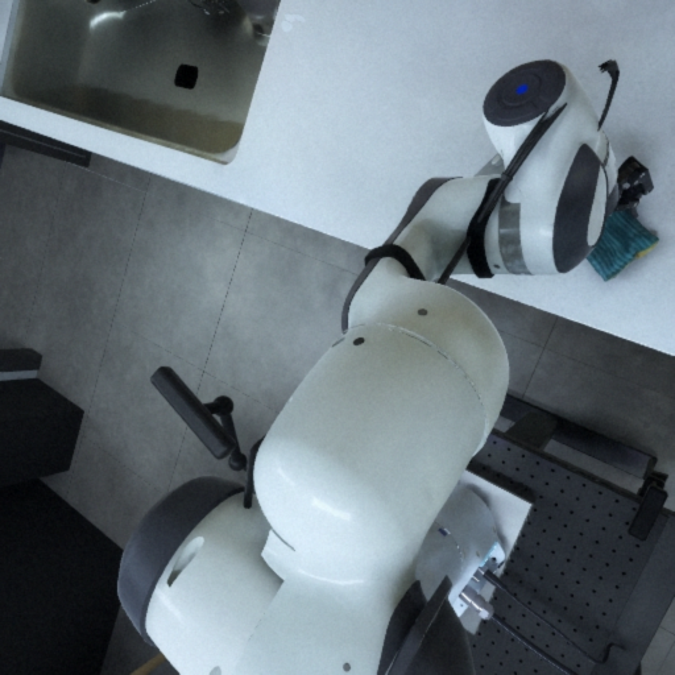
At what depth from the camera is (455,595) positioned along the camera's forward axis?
803mm

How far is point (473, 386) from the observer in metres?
0.29

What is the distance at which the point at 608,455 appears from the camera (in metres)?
1.45

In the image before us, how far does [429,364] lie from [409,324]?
30 mm

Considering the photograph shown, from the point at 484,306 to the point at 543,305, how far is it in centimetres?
89.9

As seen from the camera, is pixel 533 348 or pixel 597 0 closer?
pixel 597 0

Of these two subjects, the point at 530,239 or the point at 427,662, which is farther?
the point at 530,239

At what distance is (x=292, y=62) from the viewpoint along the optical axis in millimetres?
953

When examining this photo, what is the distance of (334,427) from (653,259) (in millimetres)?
619

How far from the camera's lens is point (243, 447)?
6.852ft

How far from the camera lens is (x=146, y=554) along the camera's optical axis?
0.975 feet

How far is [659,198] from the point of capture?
0.69 m

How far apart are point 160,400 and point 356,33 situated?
1805 millimetres

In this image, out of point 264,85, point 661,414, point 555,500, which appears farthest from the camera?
point 661,414

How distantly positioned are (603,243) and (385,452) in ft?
1.93

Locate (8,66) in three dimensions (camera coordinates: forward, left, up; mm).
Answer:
(1389, 867, 714)

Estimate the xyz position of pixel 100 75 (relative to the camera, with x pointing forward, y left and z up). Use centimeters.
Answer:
(150.7, 67.7, 74.8)

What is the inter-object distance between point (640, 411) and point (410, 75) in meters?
1.12

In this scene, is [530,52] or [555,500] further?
[555,500]

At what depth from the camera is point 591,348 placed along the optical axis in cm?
149.8

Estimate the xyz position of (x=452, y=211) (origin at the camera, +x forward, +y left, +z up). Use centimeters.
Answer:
(49.2, -10.8, 11.7)

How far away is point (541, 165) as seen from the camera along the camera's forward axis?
43.7 cm

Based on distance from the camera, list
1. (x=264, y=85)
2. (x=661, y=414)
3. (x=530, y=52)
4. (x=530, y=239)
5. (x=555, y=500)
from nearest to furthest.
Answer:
1. (x=530, y=239)
2. (x=530, y=52)
3. (x=555, y=500)
4. (x=264, y=85)
5. (x=661, y=414)
